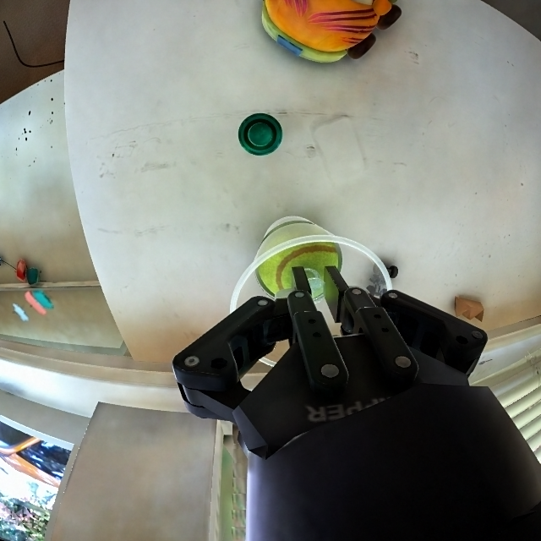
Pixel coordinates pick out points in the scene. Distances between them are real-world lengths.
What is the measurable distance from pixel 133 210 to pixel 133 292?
9.3cm

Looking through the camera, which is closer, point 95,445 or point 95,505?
point 95,505

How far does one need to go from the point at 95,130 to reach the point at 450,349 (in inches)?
11.55

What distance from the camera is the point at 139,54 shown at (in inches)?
6.03

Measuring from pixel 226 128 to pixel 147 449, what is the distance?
30.6cm

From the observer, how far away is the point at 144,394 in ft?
0.770

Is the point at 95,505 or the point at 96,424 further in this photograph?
the point at 96,424

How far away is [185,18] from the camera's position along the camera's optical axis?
0.142 m

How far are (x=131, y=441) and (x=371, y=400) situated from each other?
261 millimetres

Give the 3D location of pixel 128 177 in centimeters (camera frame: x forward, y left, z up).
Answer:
(20.5, 12.7, 8.4)

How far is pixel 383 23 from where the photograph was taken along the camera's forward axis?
0.435 ft

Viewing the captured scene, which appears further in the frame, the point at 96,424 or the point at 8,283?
the point at 8,283

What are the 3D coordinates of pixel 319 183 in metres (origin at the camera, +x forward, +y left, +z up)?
(0.220, -0.042, 0.075)

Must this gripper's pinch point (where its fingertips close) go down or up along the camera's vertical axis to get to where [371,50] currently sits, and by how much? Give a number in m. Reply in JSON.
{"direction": "up", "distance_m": 0.194}

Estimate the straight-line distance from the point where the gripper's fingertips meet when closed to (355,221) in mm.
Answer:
96

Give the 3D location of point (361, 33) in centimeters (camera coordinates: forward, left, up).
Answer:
(12.0, -6.0, 15.7)

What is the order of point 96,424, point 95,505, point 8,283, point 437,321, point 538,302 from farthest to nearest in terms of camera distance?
point 8,283, point 538,302, point 96,424, point 95,505, point 437,321

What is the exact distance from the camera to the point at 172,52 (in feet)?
0.515

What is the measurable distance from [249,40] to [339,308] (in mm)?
213

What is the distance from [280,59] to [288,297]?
18.6 cm

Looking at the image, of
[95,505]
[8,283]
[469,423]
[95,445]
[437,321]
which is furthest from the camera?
[8,283]

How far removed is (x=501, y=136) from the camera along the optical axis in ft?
0.628

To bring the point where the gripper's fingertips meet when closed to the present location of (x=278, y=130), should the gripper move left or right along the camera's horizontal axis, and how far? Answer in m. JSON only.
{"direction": "left", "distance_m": 0.025}

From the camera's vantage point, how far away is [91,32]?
0.132 m

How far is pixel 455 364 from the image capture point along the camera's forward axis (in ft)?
0.281

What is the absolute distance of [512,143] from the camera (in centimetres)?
19.4

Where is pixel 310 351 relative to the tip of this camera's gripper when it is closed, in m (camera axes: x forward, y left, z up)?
(-0.092, 0.015, -0.020)
